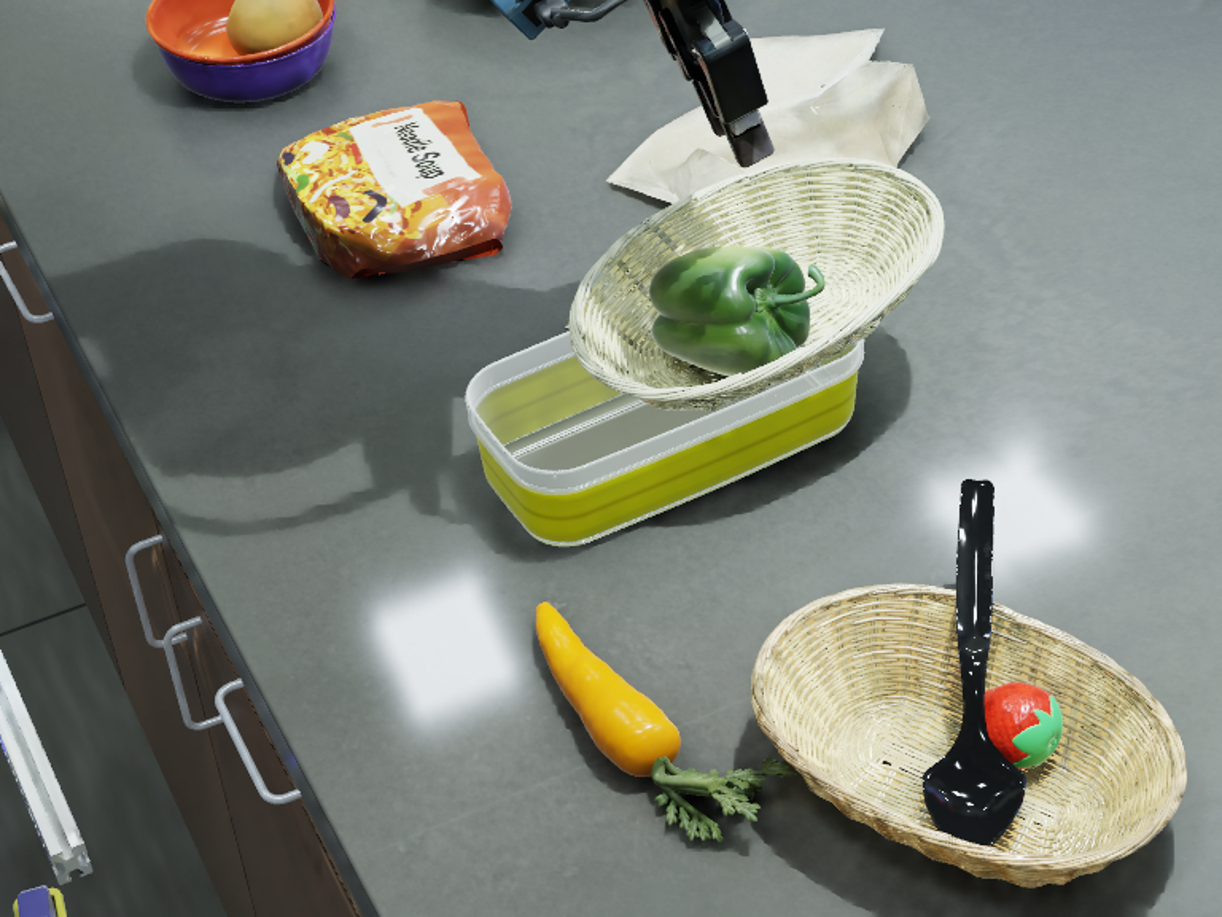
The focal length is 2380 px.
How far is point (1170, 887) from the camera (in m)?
1.185
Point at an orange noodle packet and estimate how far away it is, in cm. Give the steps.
Position in the image: (427, 210)
Opposite edges: (294, 210), (494, 171)
Size in the image = √((494 − 294)² + (210 − 171)²) = 204 px
Real size ≈ 13.9 cm
Depth = focal length × real size / size in the image = 2380 × 13.9 / 204 = 162.2 cm
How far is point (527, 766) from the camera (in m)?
1.266
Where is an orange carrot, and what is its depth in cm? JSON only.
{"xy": [581, 674], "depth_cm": 127.3}
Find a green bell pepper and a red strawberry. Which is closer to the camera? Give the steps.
Green bell pepper: pixel (758, 301), depth ≈ 136.6 cm
Red strawberry: pixel (1038, 725), depth ≈ 121.4 cm
Comparison: 121.4 < 136.6
Closer: red strawberry
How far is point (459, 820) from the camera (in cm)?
124.2
